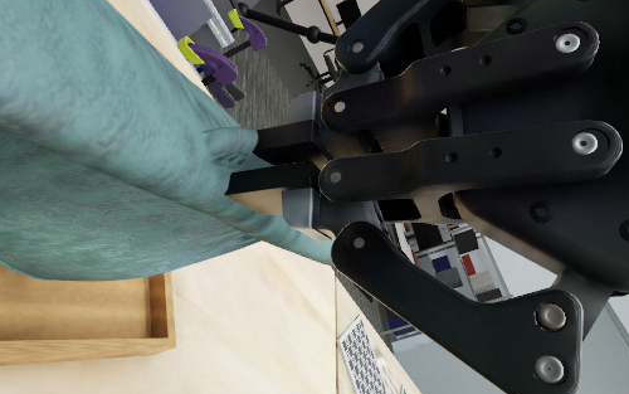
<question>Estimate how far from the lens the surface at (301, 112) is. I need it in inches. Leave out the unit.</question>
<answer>4.4</answer>
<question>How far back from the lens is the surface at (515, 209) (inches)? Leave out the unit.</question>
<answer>2.9</answer>
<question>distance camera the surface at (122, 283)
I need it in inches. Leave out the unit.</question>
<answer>12.1</answer>
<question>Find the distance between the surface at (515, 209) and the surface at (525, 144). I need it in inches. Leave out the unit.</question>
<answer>0.6</answer>
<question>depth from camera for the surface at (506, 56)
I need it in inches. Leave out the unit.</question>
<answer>3.2</answer>
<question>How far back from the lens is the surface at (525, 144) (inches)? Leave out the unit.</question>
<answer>2.8</answer>
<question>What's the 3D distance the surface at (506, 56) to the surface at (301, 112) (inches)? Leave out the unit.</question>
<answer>2.3</answer>
